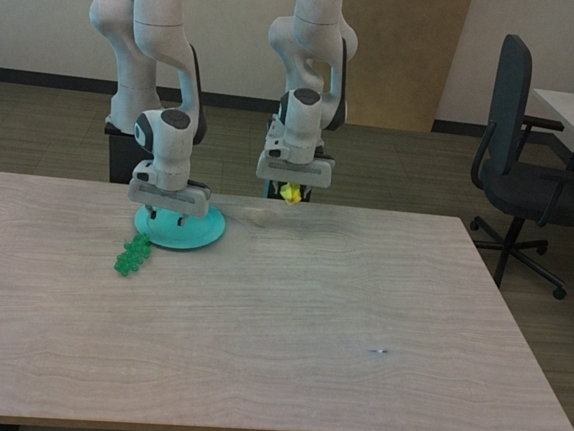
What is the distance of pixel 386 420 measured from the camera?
3.868 feet

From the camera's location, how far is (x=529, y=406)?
1266 mm

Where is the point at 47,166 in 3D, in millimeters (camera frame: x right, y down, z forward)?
(-1299, -265, 3164)

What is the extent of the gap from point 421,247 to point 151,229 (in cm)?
76.8

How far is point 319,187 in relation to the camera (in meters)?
3.417

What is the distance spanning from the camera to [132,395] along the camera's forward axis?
3.719 ft

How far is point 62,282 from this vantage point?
1363mm

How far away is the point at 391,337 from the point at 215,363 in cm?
42.1

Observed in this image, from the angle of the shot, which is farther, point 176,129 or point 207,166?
point 207,166

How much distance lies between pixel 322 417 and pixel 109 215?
819 millimetres

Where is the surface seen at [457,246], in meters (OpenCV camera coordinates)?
(0.504, 0.092, 1.743)

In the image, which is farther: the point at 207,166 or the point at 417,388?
the point at 207,166

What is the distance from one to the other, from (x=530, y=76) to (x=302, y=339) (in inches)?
61.57

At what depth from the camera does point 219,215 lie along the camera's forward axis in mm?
1665

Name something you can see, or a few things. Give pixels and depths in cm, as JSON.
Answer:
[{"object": "green grapes", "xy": [135, 246], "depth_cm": 145.1}]

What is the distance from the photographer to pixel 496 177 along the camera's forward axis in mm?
2779

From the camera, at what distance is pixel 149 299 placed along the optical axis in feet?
4.464

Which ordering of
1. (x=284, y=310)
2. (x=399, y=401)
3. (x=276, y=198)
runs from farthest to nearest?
1. (x=276, y=198)
2. (x=284, y=310)
3. (x=399, y=401)
